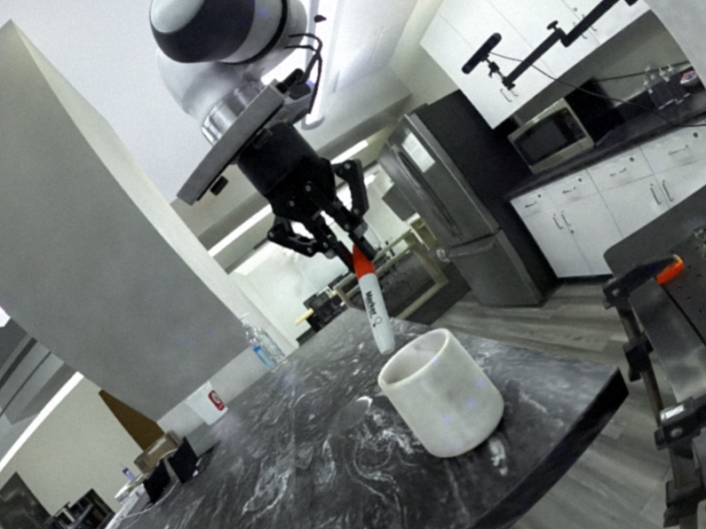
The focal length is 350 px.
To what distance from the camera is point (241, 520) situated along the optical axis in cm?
43.8

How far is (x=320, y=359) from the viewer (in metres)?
1.18

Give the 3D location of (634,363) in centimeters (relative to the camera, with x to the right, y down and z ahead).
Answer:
(32.3, 11.1, 30.1)

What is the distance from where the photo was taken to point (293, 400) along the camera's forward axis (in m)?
0.91

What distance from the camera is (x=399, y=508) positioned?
0.934 feet

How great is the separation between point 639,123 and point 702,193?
1613 mm

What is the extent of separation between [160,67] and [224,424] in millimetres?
1295

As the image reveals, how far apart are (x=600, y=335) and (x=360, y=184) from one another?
192.2 centimetres

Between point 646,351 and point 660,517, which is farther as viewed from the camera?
point 660,517

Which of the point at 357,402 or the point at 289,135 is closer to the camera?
the point at 289,135

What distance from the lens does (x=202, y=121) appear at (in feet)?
1.07

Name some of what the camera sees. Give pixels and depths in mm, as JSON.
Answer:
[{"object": "clear plastic bottle", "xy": [263, 352], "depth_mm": 1569}, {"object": "white bucket", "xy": [209, 404], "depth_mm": 1430}, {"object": "microwave", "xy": [575, 111], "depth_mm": 1613}, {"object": "white mug", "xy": [416, 381], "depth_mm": 295}]

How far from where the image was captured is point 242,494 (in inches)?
20.82

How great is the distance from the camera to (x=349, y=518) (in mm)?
312

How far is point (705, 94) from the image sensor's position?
35.25 inches

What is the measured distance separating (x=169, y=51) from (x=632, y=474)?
1.56 metres

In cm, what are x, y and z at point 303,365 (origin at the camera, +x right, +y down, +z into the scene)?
(-18.9, 37.7, 127.6)

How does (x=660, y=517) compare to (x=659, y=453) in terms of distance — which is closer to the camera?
(x=660, y=517)
